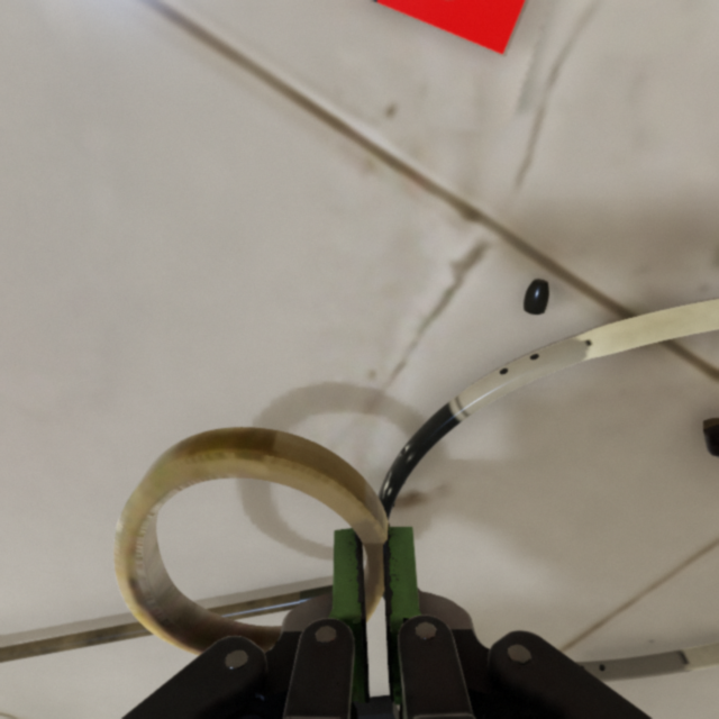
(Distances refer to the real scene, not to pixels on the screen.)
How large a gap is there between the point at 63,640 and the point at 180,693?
0.203 meters

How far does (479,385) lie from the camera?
0.567 ft

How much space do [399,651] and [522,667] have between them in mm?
24

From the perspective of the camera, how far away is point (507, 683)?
0.095 meters

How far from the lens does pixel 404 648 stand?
10.2 centimetres

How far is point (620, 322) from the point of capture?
0.162 m

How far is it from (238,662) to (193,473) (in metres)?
0.048

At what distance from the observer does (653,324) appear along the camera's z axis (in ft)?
0.516

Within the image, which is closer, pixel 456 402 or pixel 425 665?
pixel 425 665

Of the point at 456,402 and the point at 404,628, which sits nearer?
the point at 404,628

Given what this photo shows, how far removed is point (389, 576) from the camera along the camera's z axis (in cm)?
12.7

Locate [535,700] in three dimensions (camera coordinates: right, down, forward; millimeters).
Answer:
(32, 63, 92)

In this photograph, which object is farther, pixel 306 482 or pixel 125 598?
pixel 125 598

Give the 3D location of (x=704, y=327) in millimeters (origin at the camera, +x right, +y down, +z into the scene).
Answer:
(108, -10, 156)

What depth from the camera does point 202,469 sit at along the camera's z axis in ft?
0.426

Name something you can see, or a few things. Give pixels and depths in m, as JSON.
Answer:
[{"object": "small black cylinder", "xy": [531, 301], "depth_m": 0.161}, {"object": "olive-yellow tape roll", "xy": [229, 445], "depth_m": 0.129}]

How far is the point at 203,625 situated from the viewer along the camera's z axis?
16.8 cm

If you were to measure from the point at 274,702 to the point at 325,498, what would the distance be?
47mm
